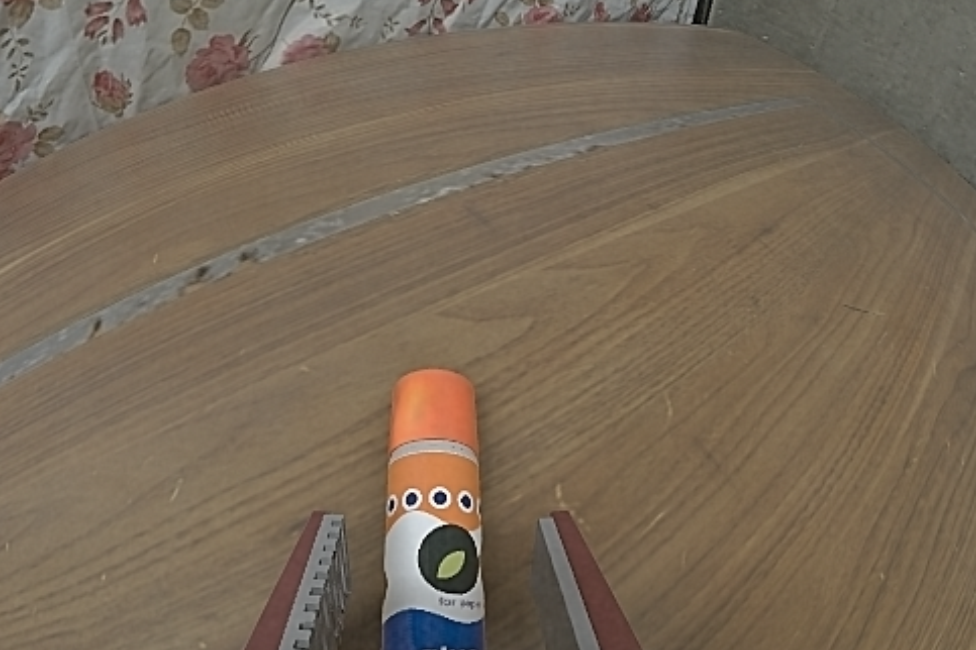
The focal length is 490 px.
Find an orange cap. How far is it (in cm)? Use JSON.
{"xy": [419, 398], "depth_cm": 14.5}
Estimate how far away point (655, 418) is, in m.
0.170
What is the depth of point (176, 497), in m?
0.149
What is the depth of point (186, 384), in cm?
17.9
